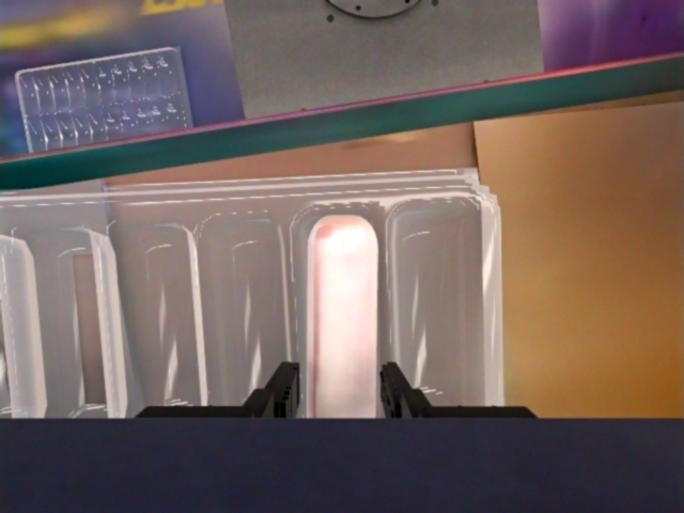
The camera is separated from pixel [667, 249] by 19 centimetres.
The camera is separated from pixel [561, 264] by 19 centimetres.
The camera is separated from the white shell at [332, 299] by 16 centimetres.
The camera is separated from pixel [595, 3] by 98 centimetres.
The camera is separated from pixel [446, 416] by 8 centimetres.
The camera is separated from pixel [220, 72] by 99 centimetres.
